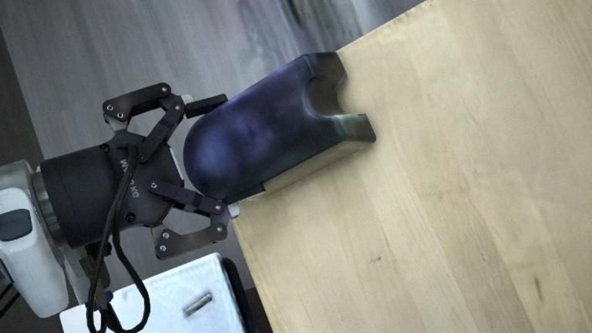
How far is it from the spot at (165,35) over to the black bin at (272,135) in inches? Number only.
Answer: 51.3
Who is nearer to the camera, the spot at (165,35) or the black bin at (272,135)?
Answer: black bin at (272,135)
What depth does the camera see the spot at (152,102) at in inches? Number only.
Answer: 17.4
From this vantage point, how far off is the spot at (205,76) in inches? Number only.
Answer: 61.4
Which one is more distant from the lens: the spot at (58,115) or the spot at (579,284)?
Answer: spot at (58,115)
